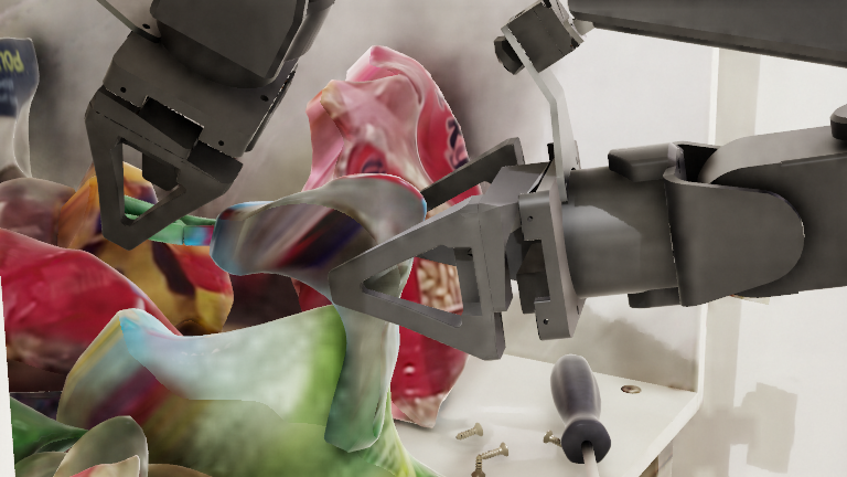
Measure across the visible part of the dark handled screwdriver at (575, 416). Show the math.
Physical span ≈ 2.2 cm
Opposite edges: (561, 420), (600, 411)
Span in pixels = √((600 − 561)² + (420 − 411)²) = 40 px
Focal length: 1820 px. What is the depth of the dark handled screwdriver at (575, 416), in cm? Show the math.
Depth = focal length × physical span / span in pixels = 1820 × 2.2 / 40 = 100.1 cm
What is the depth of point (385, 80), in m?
1.012
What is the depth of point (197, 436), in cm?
85.9
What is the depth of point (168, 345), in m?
0.862
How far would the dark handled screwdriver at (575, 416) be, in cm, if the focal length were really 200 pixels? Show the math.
Depth = focal length × physical span / span in pixels = 200 × 2.2 / 40 = 11.0 cm
